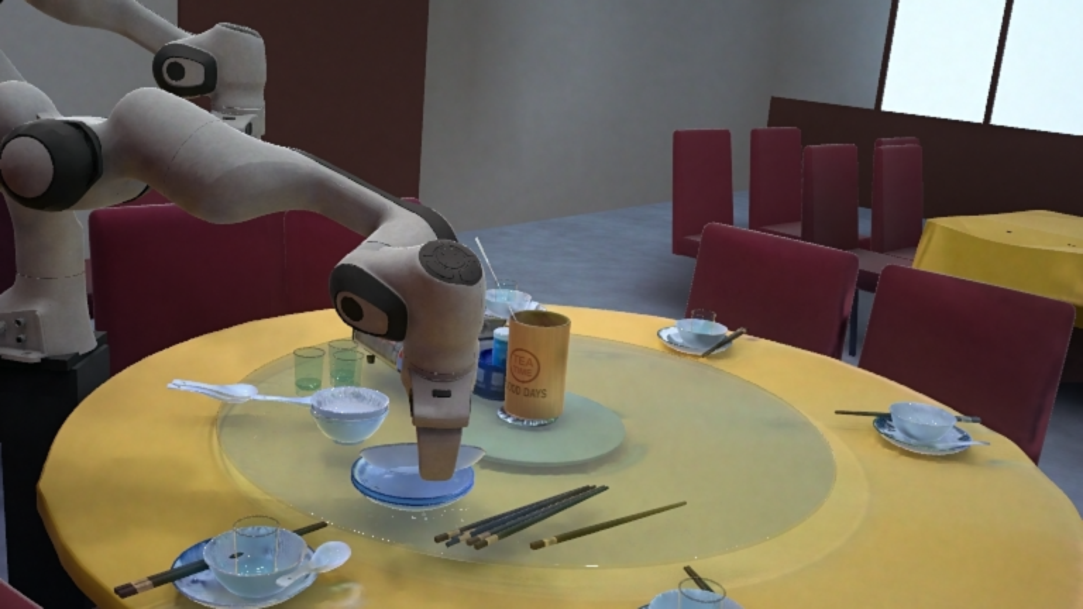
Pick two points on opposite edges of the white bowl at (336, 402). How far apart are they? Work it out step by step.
Real span: about 11.0 cm
Edges: (311, 403), (387, 403)
Span in pixels = 387 - 311 = 76 px
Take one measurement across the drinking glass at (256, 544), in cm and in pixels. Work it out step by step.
Real span: about 4.7 cm
Edges: (234, 544), (277, 544)
Span in pixels = 277 - 234 = 43 px
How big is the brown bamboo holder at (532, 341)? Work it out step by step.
Real span: about 18.2 cm
Edges: (533, 418), (540, 310)
Span in pixels = sqrt((540 - 533)^2 + (418 - 310)^2) = 108 px
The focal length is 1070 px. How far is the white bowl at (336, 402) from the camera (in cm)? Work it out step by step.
Distance from the camera = focal length * real span / span in pixels = 1070 * 11.0 / 76 = 154.9 cm
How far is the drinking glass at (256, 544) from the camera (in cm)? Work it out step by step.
Distance from the camera = focal length * real span / span in pixels = 1070 * 4.7 / 43 = 117.0 cm
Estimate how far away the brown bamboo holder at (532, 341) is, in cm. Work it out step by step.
Distance from the camera = focal length * real span / span in pixels = 1070 * 18.2 / 108 = 180.3 cm
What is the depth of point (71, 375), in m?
1.87
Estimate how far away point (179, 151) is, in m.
1.19
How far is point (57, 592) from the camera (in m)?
1.99
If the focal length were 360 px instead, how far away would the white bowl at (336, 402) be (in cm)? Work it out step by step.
Distance from the camera = focal length * real span / span in pixels = 360 * 11.0 / 76 = 52.1 cm
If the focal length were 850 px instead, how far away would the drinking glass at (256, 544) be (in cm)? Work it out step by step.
Distance from the camera = focal length * real span / span in pixels = 850 * 4.7 / 43 = 92.9 cm
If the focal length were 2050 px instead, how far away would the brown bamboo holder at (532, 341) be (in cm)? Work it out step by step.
Distance from the camera = focal length * real span / span in pixels = 2050 * 18.2 / 108 = 345.5 cm
